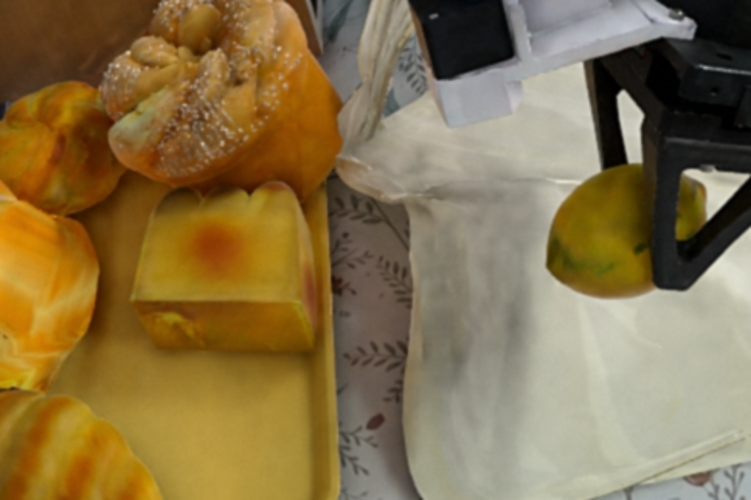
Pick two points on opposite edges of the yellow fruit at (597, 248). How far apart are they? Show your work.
Actual size ≈ 4.7 cm
Endpoints: (589, 178), (603, 299)
Size in the image = √((603 - 589)² + (299 - 178)²) = 122 px
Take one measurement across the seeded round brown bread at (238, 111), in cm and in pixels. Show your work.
Actual size ≈ 12.8 cm
Endpoints: (145, 33), (321, 181)
Size in the image = √((321 - 145)² + (181 - 33)²) = 230 px
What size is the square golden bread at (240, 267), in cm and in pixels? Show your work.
Actual size ≈ 9.1 cm
Endpoints: (138, 267), (314, 267)
Size in the image = 314 - 138 = 176 px
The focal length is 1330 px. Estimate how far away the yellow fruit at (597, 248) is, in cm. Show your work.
Depth = focal length · actual size / size in the image = 1330 · 4.7 / 122 = 51.2 cm
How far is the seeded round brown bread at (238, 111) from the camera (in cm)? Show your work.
Depth = focal length · actual size / size in the image = 1330 · 12.8 / 230 = 74.0 cm
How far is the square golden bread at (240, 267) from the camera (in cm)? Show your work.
Depth = focal length · actual size / size in the image = 1330 · 9.1 / 176 = 68.8 cm
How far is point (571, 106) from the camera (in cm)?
69.8
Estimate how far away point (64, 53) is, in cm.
83.2
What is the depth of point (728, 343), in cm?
60.2
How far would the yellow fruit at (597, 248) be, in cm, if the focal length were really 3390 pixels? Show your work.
Depth = focal length · actual size / size in the image = 3390 · 4.7 / 122 = 130.6 cm
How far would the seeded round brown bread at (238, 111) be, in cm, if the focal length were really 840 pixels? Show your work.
Depth = focal length · actual size / size in the image = 840 · 12.8 / 230 = 46.7 cm
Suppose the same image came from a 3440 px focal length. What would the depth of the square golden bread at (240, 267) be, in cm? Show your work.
Depth = focal length · actual size / size in the image = 3440 · 9.1 / 176 = 177.9 cm
